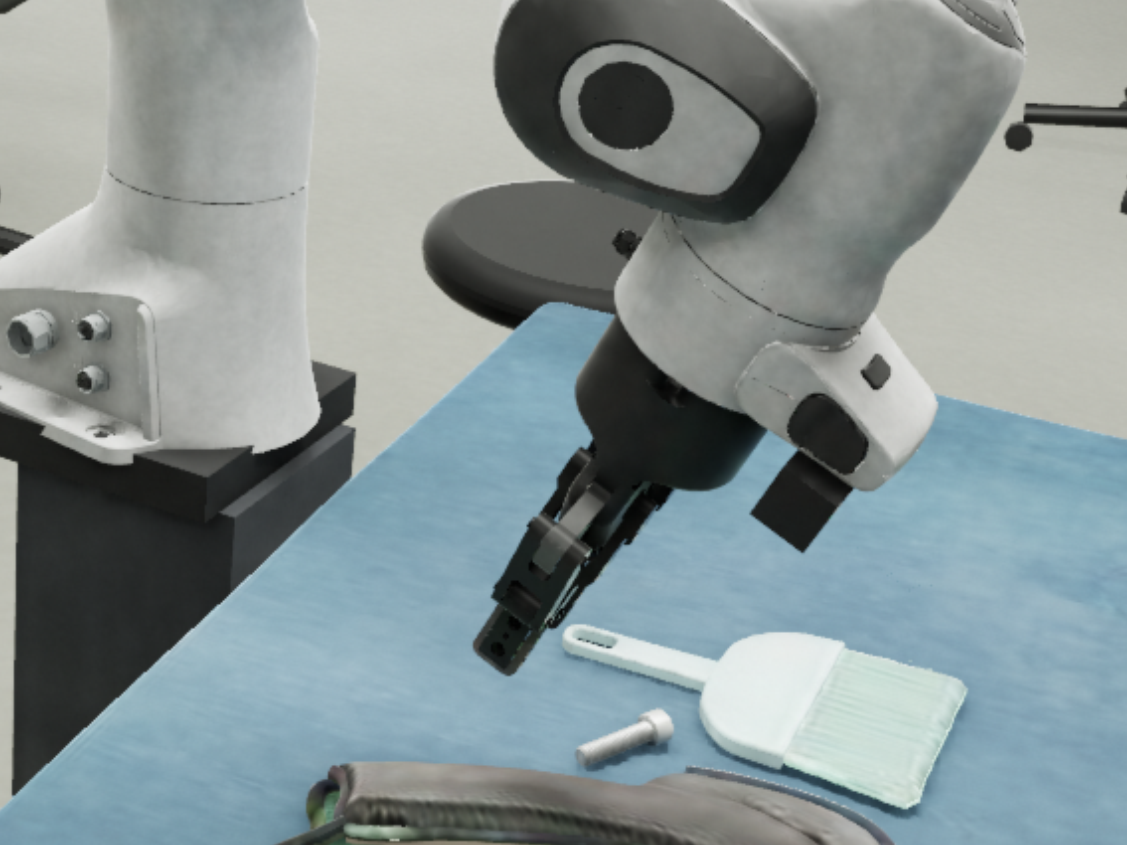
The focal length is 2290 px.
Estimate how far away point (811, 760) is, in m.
1.055
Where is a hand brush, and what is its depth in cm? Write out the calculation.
Position in the image: (809, 722)
Edge pixels: (566, 629), (942, 746)
Apparent span = √((942 - 566)² + (746 - 629)²) = 394 px
Real span ≈ 19.4 cm
Depth = focal length × real span / apparent span = 2290 × 19.4 / 394 = 112.8 cm
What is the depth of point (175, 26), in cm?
114.2
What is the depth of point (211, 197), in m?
1.192
